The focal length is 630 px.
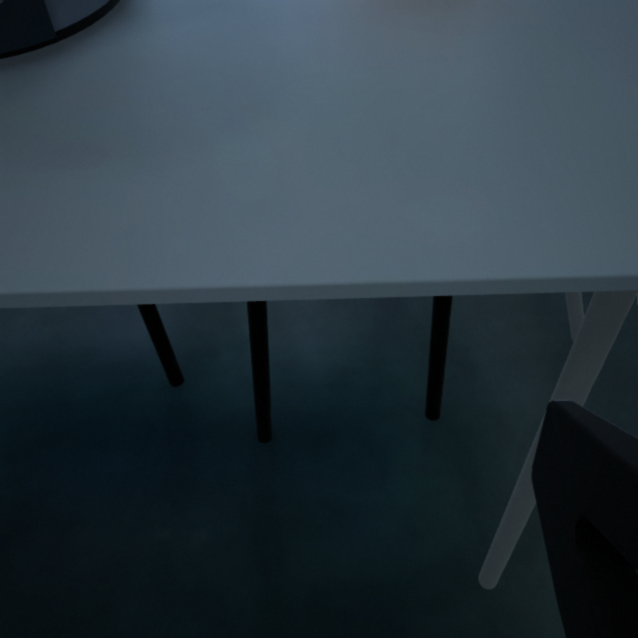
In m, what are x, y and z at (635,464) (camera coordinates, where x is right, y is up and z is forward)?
(0.031, -0.014, 0.062)

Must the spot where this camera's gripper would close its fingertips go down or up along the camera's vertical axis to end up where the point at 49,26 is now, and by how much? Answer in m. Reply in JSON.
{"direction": "up", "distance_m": 0.220}

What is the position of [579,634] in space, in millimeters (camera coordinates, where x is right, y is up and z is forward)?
(30, -36, 73)

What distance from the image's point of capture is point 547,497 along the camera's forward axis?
83 millimetres

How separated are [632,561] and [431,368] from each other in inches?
38.14

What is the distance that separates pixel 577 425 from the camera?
0.240 ft

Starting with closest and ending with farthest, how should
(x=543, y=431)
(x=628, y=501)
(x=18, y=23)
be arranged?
(x=628, y=501) < (x=543, y=431) < (x=18, y=23)

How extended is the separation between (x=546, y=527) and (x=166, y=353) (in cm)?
105.6

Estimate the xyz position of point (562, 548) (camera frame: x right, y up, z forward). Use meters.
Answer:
(0.030, -0.028, 0.078)

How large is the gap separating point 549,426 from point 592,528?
0.044 ft

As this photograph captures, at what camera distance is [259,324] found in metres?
0.883

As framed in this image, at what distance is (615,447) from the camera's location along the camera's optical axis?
6.6cm

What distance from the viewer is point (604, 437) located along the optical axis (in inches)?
2.70

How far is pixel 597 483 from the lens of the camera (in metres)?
0.068

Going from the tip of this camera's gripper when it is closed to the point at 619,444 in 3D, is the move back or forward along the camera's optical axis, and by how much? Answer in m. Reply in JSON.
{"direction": "back", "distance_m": 0.021}

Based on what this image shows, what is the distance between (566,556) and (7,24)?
478 mm

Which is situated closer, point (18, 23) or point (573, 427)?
point (573, 427)

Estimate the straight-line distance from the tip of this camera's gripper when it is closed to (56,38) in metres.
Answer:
0.467

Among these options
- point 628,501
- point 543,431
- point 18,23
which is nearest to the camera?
point 628,501

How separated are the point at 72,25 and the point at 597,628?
0.509m

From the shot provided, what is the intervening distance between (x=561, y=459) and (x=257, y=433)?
1.026m

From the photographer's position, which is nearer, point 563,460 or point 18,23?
point 563,460

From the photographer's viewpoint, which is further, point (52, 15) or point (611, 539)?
point (52, 15)

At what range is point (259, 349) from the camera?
36.17 inches

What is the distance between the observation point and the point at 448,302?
905 mm

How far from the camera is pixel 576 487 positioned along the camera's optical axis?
0.073 meters

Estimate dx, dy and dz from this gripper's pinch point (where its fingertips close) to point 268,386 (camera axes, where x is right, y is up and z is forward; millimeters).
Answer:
(-64, -88, 902)
